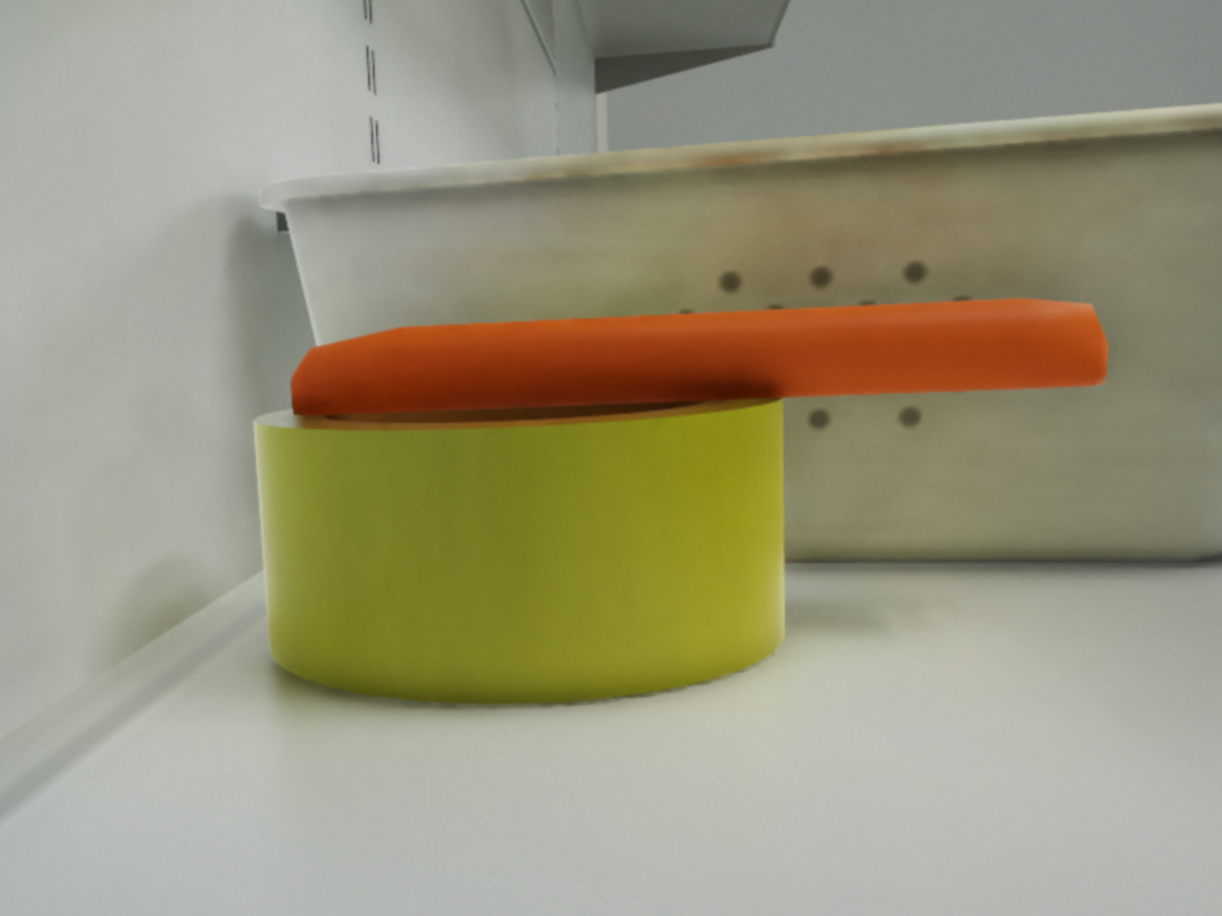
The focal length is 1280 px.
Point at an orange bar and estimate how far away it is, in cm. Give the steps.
Position in the image: (849, 355)
Edges: (293, 370), (1106, 340)
Apparent span = √((1106 - 293)² + (370 - 340)²) = 814 px
True span ≈ 14.6 cm
Depth = focal length × true span / apparent span = 1280 × 14.6 / 814 = 23.0 cm
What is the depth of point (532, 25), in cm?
109.8
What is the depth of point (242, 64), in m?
0.327
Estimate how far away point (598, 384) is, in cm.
23.6
